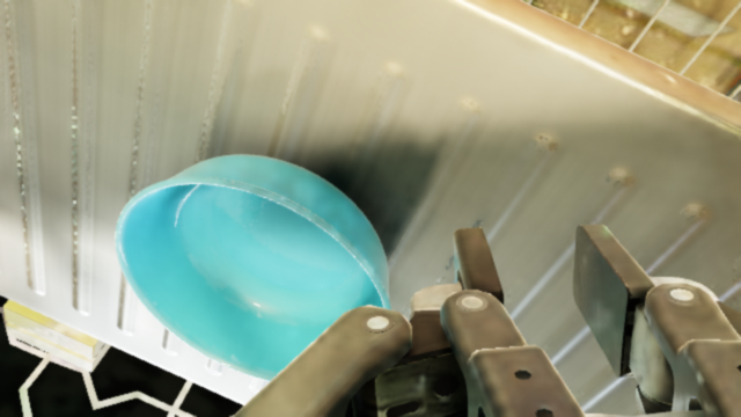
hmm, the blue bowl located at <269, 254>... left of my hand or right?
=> left
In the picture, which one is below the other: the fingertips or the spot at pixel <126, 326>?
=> the spot at pixel <126, 326>
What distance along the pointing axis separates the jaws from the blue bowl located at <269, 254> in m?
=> 0.113 metres
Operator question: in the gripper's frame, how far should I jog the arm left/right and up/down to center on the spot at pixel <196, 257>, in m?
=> left by 0.123 metres, down by 0.055 metres
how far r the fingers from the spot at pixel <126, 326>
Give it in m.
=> 0.283 metres
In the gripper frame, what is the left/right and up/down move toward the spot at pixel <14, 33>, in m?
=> left by 0.183 metres, up by 0.046 metres
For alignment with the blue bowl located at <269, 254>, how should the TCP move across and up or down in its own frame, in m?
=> left by 0.089 metres, down by 0.052 metres
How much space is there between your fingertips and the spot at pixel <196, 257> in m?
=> 0.179 metres
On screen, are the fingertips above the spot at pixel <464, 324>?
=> yes
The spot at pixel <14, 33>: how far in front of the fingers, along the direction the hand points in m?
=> 0.108 metres
